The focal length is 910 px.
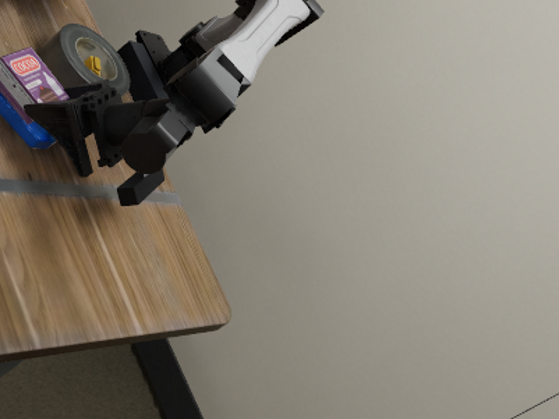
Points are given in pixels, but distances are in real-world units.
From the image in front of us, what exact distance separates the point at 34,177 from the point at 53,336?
0.761 feet

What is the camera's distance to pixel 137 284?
1.24 metres

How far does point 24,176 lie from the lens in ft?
3.88

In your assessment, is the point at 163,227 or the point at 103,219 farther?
the point at 163,227

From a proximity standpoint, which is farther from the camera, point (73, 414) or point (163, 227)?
point (73, 414)

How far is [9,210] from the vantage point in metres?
1.13

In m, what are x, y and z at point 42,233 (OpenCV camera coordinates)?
(-0.294, 0.028, 1.152)

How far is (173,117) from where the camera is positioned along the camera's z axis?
1119 millimetres

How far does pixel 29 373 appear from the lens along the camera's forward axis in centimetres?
226.2

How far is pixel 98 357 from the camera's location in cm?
247.5

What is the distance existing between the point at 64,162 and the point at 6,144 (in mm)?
96

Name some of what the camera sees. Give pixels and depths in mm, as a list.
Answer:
- purple package [29,78]: 1199 mm

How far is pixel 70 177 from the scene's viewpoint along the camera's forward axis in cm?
125.6

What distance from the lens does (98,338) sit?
1127mm

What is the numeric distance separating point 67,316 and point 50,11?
57.0cm

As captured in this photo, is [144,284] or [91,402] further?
[91,402]

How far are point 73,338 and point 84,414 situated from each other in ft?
4.29

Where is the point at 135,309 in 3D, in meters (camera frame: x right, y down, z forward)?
(-0.186, 0.129, 1.211)
